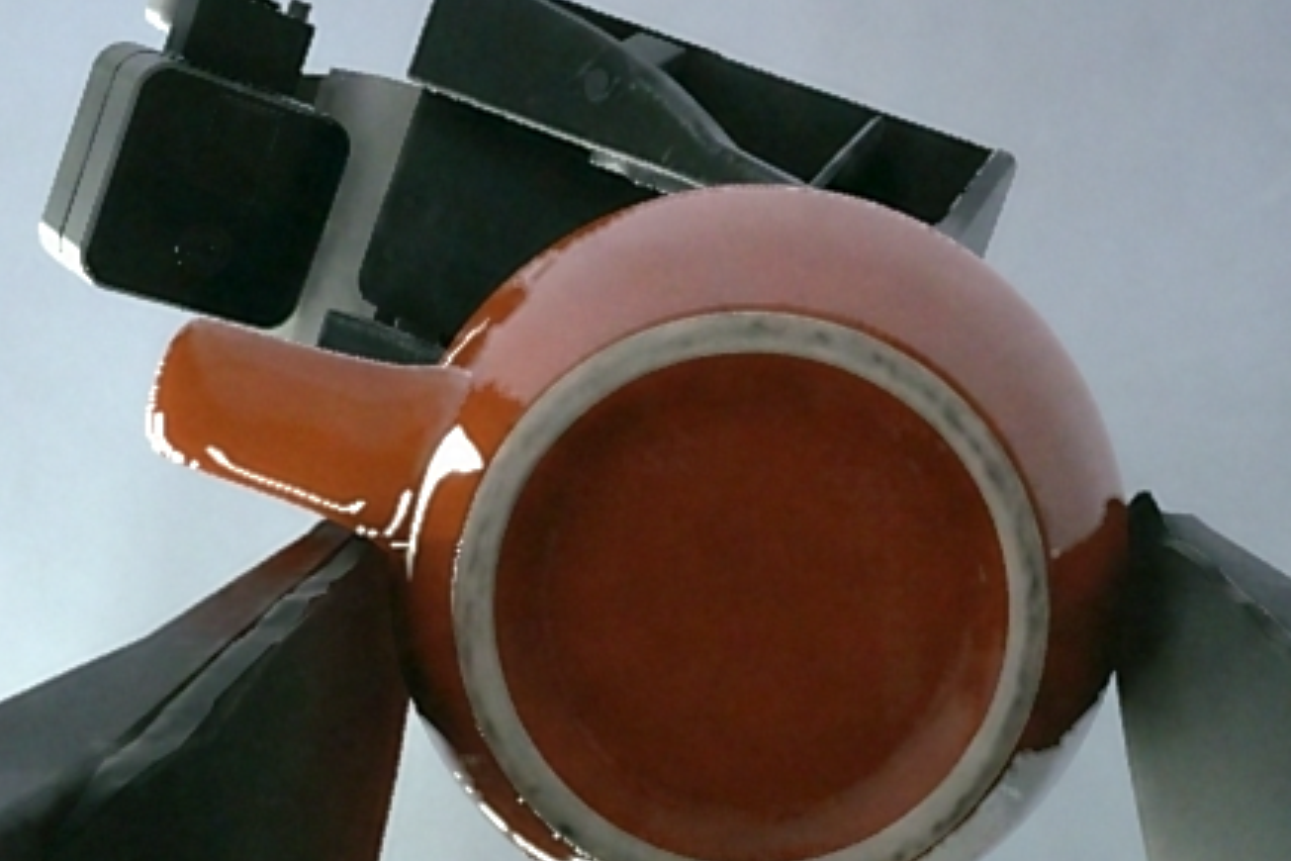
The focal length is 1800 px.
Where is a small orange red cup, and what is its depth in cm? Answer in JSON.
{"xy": [782, 417], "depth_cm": 11.6}
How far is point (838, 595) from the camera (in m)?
0.12
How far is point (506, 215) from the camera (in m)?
0.31
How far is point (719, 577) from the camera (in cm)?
11.7
